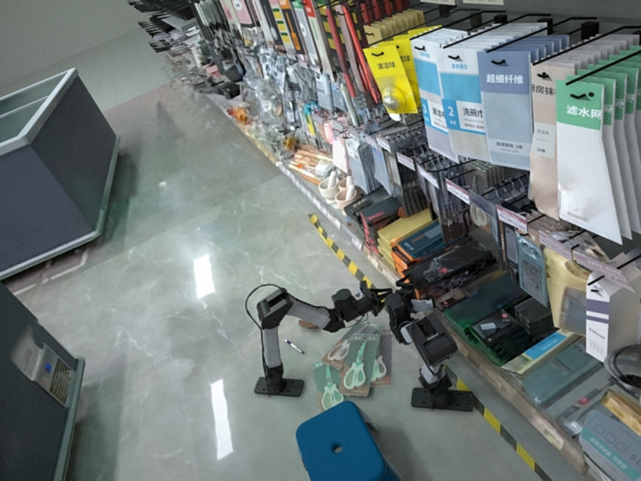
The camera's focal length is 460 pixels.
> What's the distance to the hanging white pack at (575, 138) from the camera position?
It's roughly 0.86 m from the lens.
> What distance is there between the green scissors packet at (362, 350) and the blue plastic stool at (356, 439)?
Estimated: 0.47 m.
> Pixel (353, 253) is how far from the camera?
Its depth is about 2.29 m.
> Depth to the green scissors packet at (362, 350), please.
About 1.76 m.
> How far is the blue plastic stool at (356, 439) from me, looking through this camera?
Estimated at 1.31 m.
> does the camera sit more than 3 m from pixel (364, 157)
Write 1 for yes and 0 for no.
0
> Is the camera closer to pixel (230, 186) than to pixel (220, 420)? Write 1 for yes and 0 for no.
0
